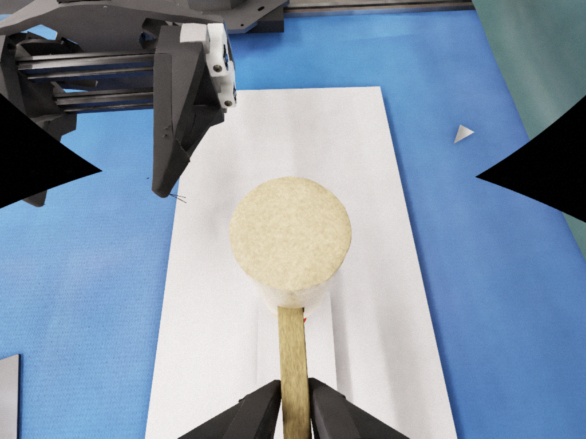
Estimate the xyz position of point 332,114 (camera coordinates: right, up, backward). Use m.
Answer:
(0.045, 0.118, -0.340)

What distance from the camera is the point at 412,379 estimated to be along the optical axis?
23.1cm

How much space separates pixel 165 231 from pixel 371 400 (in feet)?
0.76

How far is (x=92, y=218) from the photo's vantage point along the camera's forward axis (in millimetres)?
302

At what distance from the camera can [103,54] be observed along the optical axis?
6.94 inches

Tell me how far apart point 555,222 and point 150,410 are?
40.0cm

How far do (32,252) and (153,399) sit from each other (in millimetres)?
186

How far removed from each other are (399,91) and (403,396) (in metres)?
0.33

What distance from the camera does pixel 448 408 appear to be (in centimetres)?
22.3

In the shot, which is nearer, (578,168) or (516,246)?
(578,168)

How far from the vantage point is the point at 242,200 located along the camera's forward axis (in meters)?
0.11

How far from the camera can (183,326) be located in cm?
24.6

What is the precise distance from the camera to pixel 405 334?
0.24m

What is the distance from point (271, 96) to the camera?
13.82 inches

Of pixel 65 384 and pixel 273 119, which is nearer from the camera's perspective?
pixel 65 384

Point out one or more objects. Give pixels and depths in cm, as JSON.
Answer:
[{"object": "wooden hammer", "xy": [270, 242], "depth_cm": 10.3}]

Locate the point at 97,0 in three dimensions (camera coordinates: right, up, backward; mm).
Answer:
(-110, 124, -172)

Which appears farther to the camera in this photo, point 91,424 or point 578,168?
point 91,424
